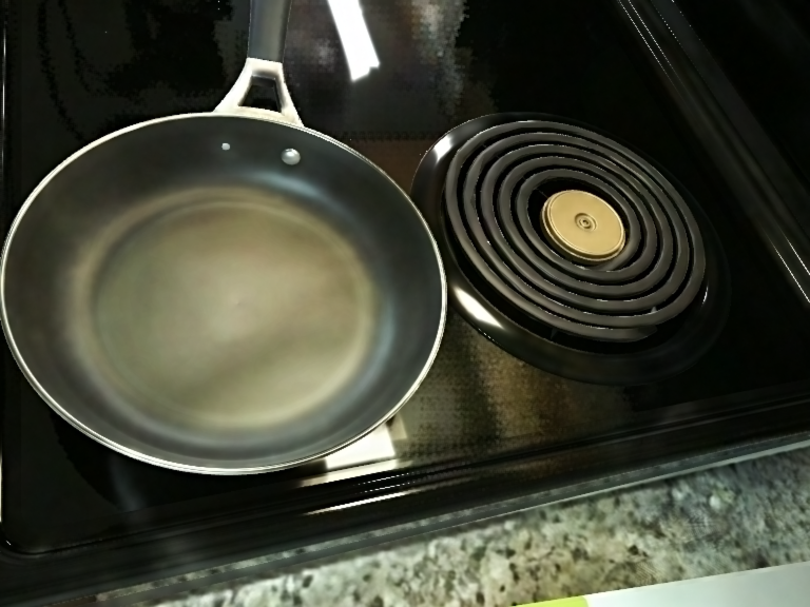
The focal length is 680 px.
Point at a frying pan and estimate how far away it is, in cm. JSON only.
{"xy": [197, 235], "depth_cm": 38.8}
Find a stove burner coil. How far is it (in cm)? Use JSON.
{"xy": [596, 240], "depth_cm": 46.7}
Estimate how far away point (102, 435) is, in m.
0.28
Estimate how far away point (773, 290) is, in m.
0.50
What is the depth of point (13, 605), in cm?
28.7
